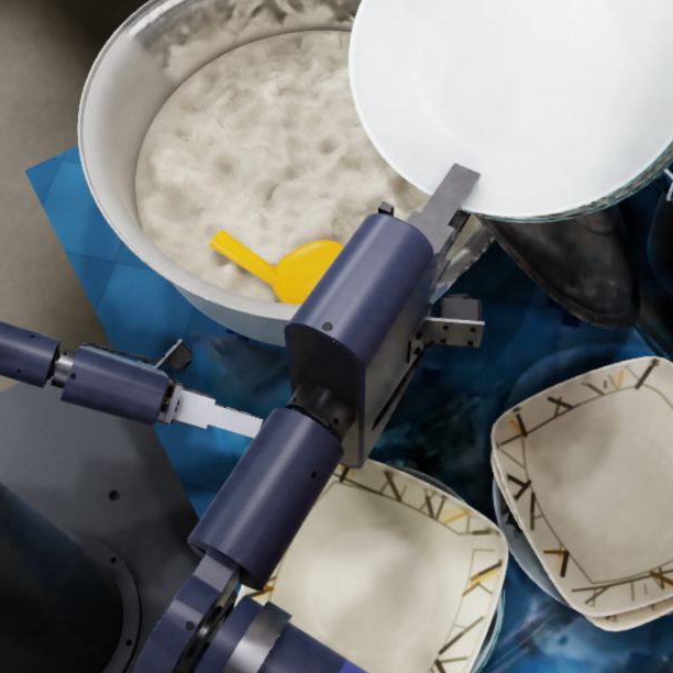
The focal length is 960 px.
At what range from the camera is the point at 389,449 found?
1003mm

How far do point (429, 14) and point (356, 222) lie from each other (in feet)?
1.217

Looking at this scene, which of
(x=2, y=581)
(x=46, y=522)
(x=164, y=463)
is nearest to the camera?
(x=2, y=581)

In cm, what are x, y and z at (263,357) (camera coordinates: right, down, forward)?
(-8.0, 2.3, 105.5)

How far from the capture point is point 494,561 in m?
0.908

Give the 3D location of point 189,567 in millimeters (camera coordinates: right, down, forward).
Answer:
(-162, 254, 1086)

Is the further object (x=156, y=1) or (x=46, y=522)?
(x=156, y=1)

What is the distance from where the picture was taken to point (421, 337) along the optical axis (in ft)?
1.830

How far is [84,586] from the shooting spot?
92.4cm

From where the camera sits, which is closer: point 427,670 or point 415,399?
point 427,670

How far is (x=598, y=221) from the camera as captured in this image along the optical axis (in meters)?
0.996

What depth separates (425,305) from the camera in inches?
21.95

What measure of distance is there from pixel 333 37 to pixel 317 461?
0.700m

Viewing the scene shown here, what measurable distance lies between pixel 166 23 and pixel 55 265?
0.818 metres

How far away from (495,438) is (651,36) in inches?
17.96

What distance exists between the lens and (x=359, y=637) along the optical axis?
90.2cm

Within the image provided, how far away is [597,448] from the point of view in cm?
96.0
